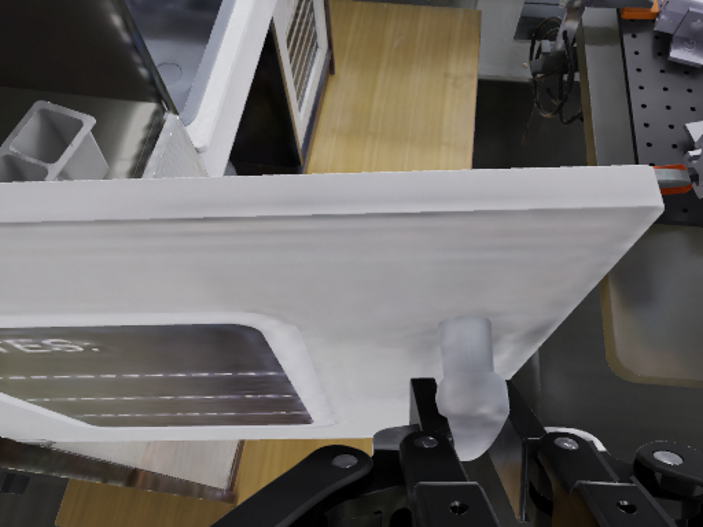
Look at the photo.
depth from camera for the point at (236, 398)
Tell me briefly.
About 0.238 metres.
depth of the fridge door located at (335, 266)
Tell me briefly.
0.118 metres from the camera.
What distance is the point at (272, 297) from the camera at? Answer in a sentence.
The point at (272, 297) sits about 0.133 metres away.
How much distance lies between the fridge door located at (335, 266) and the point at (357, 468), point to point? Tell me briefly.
About 0.040 metres.
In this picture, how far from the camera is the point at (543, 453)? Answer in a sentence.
It's 0.118 metres away.
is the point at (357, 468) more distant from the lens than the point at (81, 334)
No.
